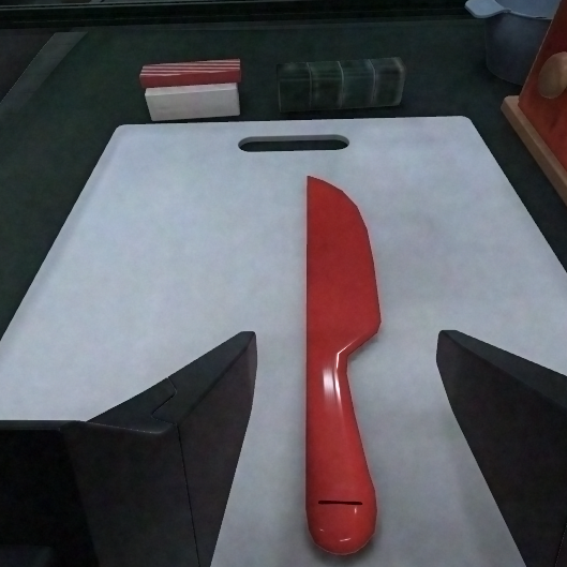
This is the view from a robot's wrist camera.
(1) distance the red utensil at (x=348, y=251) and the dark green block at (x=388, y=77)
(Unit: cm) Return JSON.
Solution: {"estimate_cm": 18.1}
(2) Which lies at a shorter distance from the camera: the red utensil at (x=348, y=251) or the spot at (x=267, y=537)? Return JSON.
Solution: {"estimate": "spot at (x=267, y=537)"}
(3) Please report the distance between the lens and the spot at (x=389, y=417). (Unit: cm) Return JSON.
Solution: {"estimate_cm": 15.4}
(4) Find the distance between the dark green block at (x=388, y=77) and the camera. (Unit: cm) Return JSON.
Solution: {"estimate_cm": 30.1}
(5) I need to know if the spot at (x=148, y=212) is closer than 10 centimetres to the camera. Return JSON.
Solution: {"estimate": false}
